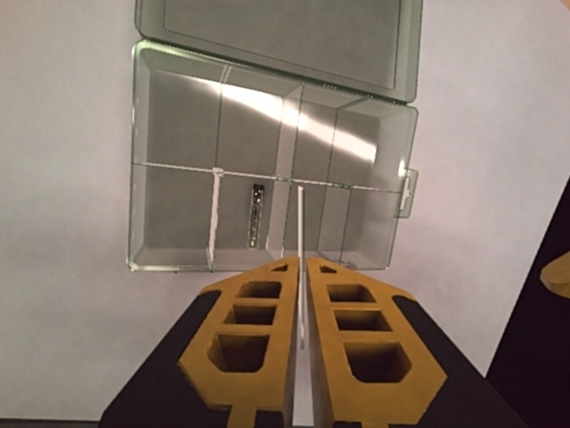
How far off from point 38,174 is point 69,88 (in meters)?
0.057

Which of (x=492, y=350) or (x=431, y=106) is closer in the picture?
(x=431, y=106)

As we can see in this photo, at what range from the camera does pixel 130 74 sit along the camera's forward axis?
0.174 metres

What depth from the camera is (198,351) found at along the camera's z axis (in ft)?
0.161

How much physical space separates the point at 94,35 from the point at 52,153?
78 mm

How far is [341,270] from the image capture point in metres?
0.083

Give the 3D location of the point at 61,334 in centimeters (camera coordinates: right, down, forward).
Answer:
(-15.8, 8.6, 18.9)

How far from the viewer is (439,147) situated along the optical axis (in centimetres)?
26.7

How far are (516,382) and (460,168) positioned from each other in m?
1.019

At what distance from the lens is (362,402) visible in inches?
1.53

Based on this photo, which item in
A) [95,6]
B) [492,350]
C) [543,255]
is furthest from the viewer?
[543,255]

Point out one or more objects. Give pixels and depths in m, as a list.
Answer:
- small clear vial [253,229]: 0.209 m

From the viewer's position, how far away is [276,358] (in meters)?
0.047

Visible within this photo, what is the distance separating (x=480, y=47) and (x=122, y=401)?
1.180 ft

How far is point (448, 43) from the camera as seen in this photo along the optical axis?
9.75 inches

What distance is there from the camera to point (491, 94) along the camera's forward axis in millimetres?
276

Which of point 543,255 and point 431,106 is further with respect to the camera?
point 543,255

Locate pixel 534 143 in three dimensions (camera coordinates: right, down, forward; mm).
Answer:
(288, -81, 311)
